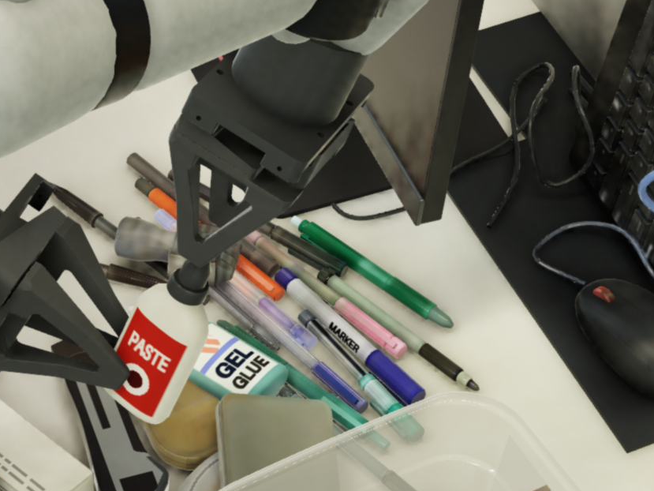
camera depth of the white marker @ (x=313, y=301) = 1.55 m
sensor-to-white glue bottle @ (x=150, y=347) distance = 1.27 m
distance from the white marker @ (x=313, y=301) to the white glue bottle @ (x=150, y=347) = 0.29 m
